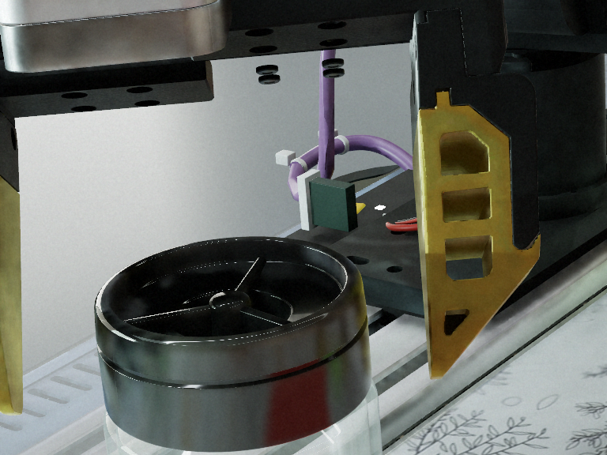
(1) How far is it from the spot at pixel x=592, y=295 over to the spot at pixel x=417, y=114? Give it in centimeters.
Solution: That's roughly 30.0 cm.
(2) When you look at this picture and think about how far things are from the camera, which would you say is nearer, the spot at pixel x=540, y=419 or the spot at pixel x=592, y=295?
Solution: the spot at pixel x=540, y=419
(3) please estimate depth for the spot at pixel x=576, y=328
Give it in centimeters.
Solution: It's 64.2 cm away.
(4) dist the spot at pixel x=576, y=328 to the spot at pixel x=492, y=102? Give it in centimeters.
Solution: Just about 25.6 cm.
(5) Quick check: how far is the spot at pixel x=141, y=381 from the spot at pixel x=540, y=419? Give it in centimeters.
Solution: About 23.3 cm apart.
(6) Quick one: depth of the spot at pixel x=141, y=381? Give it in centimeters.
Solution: It's 37.9 cm away.
